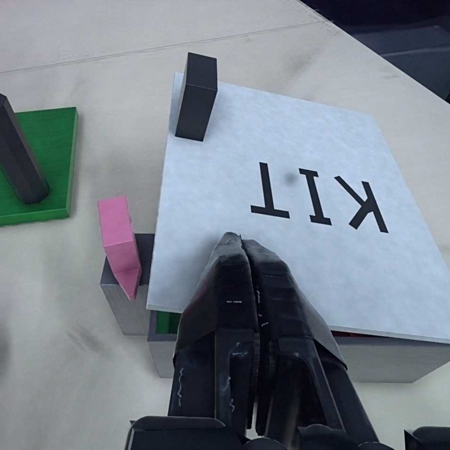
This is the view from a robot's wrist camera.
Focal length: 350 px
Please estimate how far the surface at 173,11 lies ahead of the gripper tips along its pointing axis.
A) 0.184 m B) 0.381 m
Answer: B) 0.381 m
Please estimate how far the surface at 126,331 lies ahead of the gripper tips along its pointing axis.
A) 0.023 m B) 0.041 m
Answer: A) 0.023 m
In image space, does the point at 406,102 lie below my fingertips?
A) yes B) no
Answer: B) no
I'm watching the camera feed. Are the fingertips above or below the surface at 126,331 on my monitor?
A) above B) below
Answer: A) above
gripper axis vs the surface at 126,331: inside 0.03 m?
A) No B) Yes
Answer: A) No
